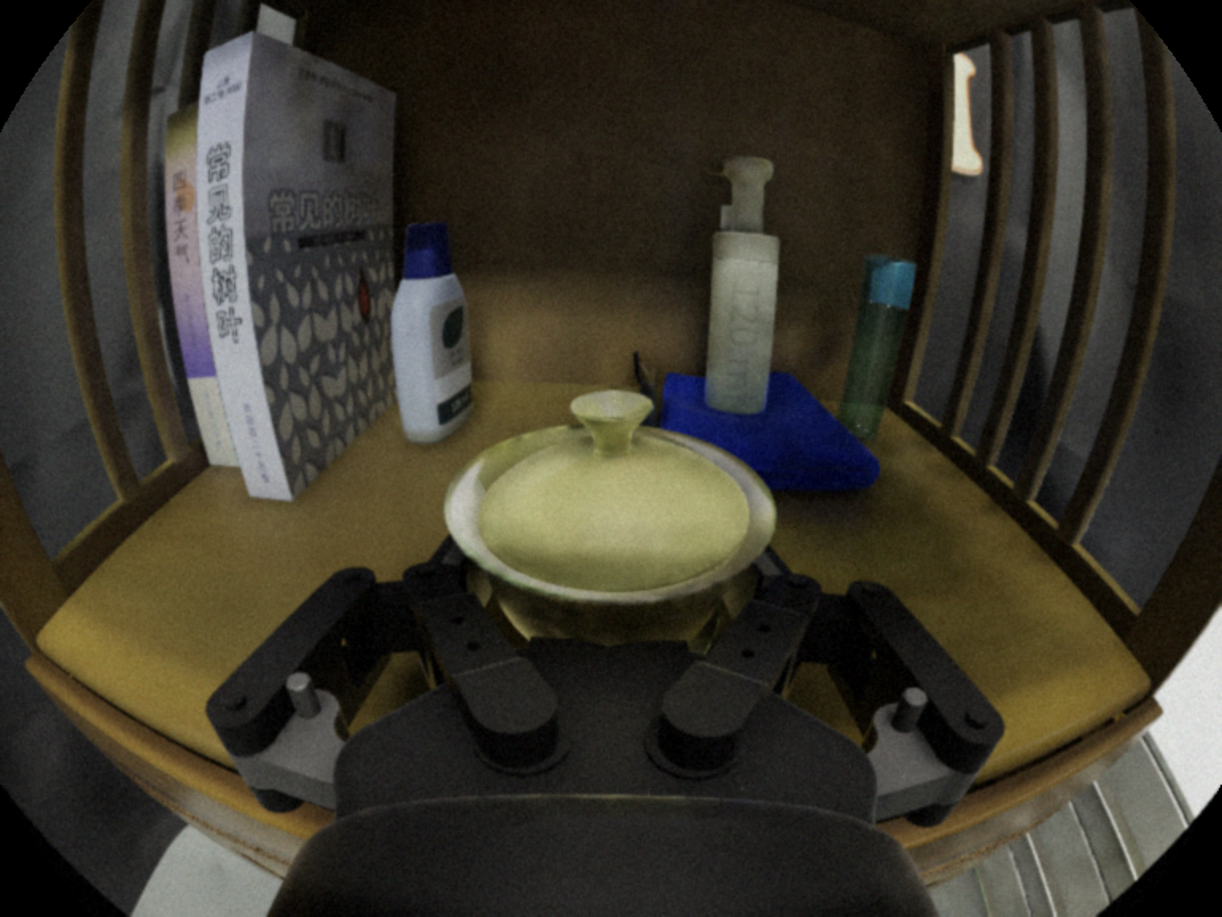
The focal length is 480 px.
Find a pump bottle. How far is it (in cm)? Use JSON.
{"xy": [735, 341], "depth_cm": 30.6}
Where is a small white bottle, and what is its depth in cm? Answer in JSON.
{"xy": [428, 400], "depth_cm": 27.4}
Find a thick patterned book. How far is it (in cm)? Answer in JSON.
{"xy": [271, 101], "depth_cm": 14.1}
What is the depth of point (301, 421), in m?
0.227
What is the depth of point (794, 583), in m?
0.105
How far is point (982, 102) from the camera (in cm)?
54.0
